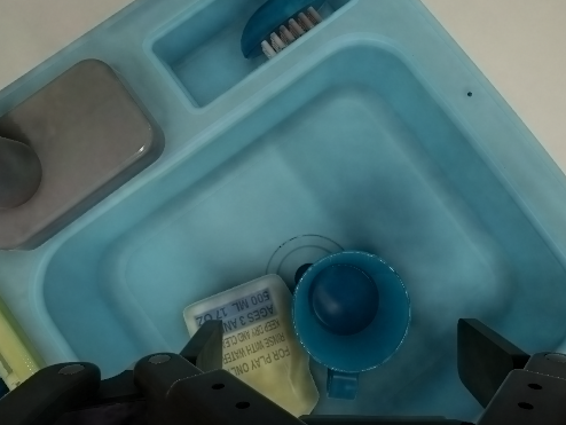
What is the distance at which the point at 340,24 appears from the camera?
192 mm

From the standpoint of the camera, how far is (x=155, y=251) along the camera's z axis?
25.3cm

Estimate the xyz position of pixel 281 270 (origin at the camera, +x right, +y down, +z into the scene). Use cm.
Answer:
(-0.1, 3.4, 25.2)

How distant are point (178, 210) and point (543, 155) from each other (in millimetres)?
193

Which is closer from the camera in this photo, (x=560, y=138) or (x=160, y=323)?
(x=160, y=323)

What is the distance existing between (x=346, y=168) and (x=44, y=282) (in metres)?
0.165

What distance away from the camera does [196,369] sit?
9.9 centimetres

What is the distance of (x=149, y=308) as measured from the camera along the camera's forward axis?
25.2 cm

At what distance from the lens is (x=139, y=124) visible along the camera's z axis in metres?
0.178

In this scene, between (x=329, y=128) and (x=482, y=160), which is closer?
(x=482, y=160)

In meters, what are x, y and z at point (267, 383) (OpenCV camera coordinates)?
(-0.008, 0.088, 0.225)

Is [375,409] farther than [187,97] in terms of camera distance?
Yes

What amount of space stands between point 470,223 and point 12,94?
0.804 feet

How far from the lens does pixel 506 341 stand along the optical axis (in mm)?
120

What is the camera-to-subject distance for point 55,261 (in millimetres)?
200

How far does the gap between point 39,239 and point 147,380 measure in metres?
0.120

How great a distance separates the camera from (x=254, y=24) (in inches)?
8.09
